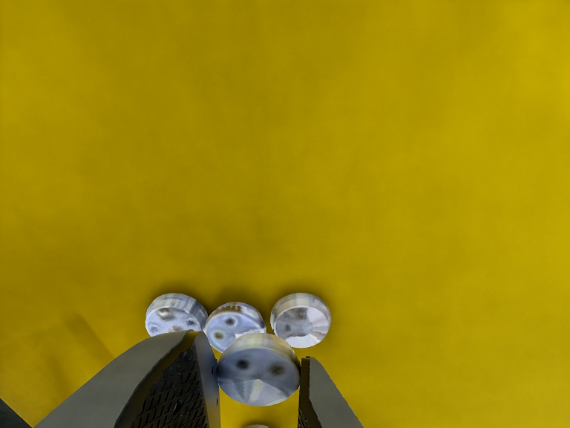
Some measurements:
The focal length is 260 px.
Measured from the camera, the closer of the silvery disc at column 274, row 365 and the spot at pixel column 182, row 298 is the silvery disc at column 274, row 365.
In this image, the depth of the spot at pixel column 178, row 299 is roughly 10.8cm.
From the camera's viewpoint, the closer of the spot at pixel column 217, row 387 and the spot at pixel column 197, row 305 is the spot at pixel column 217, row 387.
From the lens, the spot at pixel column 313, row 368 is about 7.0cm away.
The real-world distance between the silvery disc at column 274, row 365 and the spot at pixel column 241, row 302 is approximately 3.9cm.
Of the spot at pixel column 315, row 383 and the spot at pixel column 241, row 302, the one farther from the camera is the spot at pixel column 241, row 302.
